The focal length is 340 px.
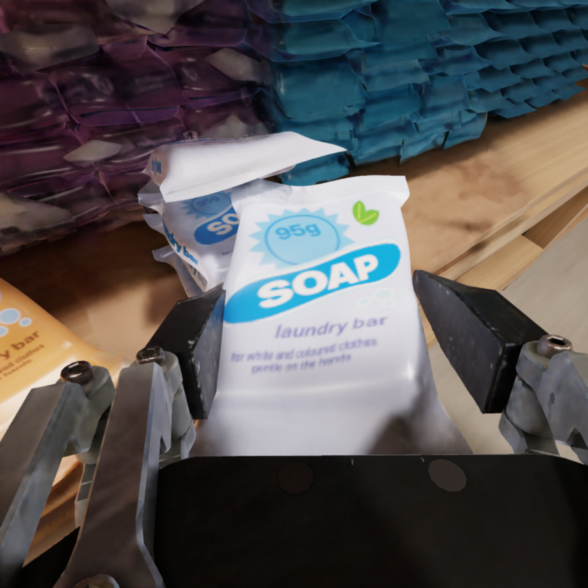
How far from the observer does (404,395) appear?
9.4cm

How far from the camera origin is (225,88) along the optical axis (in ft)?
0.898

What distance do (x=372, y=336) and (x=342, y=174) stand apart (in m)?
0.310

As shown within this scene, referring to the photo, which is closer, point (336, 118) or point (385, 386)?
point (385, 386)

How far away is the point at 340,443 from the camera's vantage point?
0.304 feet

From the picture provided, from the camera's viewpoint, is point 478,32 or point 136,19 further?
point 478,32

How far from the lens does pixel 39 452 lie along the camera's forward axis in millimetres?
43

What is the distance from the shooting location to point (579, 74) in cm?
61.0

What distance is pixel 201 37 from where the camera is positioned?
0.248 meters

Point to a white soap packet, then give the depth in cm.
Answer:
(194, 170), 15.0 cm

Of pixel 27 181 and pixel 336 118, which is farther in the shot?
pixel 336 118

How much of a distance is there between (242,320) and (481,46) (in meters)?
0.501

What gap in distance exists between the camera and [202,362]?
8.1 cm

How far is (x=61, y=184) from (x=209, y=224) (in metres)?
0.134

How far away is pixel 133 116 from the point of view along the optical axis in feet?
0.808

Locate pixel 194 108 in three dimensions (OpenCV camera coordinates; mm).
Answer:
(-84, -156, 283)

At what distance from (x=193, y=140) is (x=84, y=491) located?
0.176 metres

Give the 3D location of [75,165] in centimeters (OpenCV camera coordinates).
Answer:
(-15.6, -9.2, 24.0)
